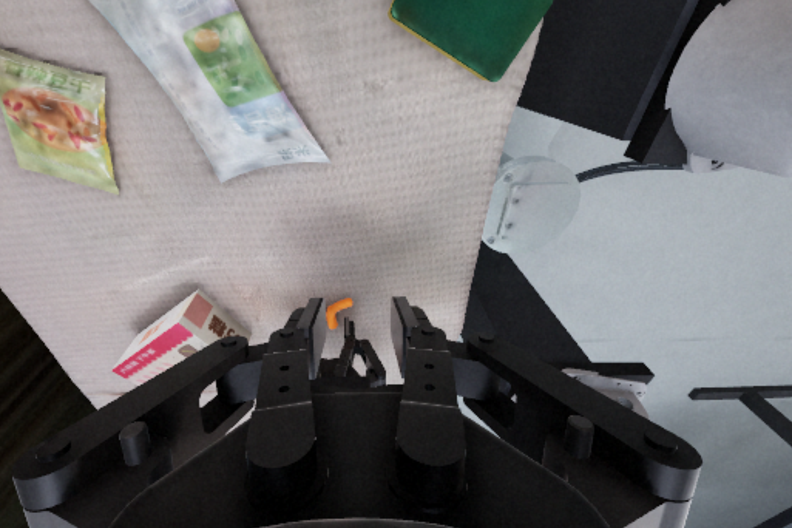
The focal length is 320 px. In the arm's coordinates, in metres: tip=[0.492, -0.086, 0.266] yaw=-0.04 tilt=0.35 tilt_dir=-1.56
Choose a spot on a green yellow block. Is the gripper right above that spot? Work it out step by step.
Green yellow block: at (499, 3)
Spot straight below the gripper: (353, 173)
Error right in the picture ~ 0.112 m
Error up in the picture ~ 0.136 m
Picture right, in the arm's axes = (cos(yaw), sin(yaw)) = (cos(-0.04), sin(-0.04)) = (0.999, -0.040)
Picture up, in the arm's axes = (-sin(yaw), cos(yaw)) = (0.040, 0.999)
Move = error right * picture right + error up * picture up = 0.112 * (0.999, -0.040) + 0.136 * (0.040, 0.999) = (0.117, 0.131) m
Goal = tip + move = (0.492, -0.086) + (0.117, 0.131) = (0.609, 0.045) m
Length of the move = sqrt(0.117**2 + 0.131**2) = 0.176 m
Lined up (within 0.02 m)? 0.176 >= 0.02, so no
